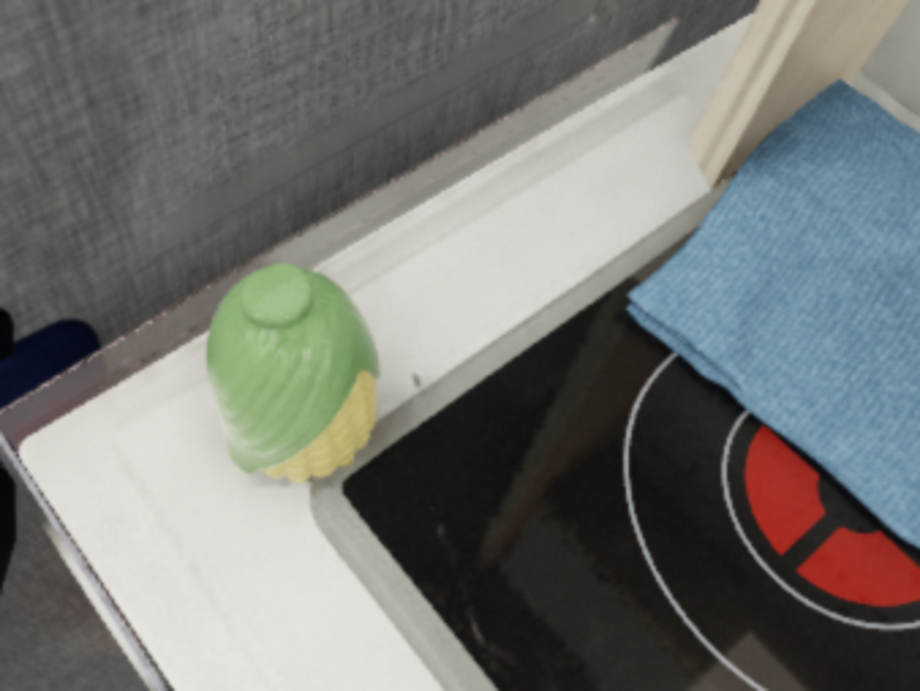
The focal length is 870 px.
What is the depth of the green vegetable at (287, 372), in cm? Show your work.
True size ≈ 3.6 cm
Edges: (211, 394), (375, 349)
Size in pixels = √((375 - 211)² + (394 - 349)²) = 170 px
Depth = focal length × true size / size in pixels = 870 × 3.6 / 170 = 18.4 cm
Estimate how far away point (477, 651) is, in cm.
18.4
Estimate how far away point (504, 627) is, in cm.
18.6
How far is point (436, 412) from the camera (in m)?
0.211
